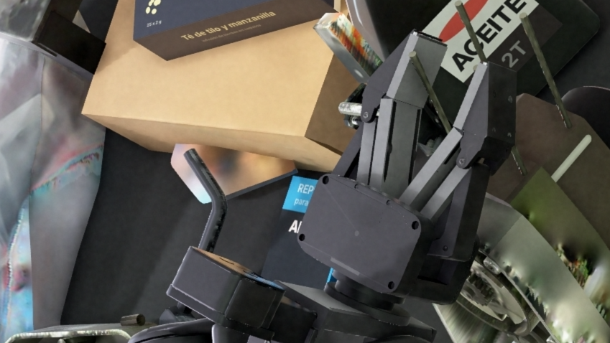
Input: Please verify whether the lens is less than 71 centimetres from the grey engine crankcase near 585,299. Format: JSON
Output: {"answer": false}
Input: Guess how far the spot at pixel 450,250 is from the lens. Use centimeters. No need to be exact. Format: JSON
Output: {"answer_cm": 108}
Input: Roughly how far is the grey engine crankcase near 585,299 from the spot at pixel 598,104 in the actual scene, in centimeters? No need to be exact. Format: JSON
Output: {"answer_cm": 13}
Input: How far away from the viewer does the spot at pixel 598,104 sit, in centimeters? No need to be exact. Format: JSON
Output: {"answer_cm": 122}
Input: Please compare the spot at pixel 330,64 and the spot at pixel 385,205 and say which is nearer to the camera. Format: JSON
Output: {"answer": "spot at pixel 385,205"}
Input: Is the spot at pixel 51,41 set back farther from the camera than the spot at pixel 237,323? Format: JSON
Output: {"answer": true}
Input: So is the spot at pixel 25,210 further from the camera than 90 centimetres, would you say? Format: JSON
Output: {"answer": true}
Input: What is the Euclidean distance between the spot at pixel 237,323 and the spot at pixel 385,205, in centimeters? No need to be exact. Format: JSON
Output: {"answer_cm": 12}
